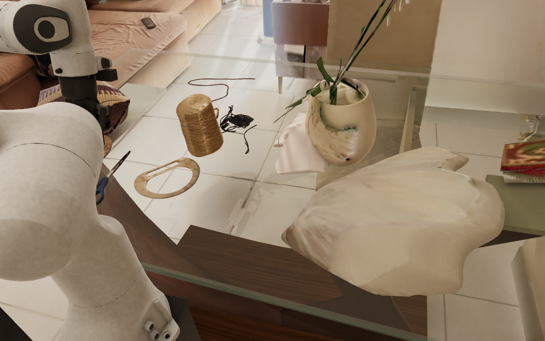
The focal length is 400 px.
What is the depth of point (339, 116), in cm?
91.0
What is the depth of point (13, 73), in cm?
205.3
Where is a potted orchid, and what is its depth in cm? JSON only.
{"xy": [336, 126], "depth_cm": 91.8}
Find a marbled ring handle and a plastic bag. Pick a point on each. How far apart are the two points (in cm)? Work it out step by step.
Marbled ring handle: pixel (141, 179), depth ≈ 99.1 cm
Plastic bag: pixel (426, 205), depth ≈ 73.7 cm
Difference in the image plane ≈ 61.7 cm
Depth difference = 99.1 - 73.7 = 25.4 cm
Distance = √(difference in the image plane² + depth difference²) = √(61.7² + 25.4²) = 66.7 cm
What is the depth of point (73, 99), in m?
0.89
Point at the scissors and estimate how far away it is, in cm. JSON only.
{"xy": [104, 182], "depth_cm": 98.7}
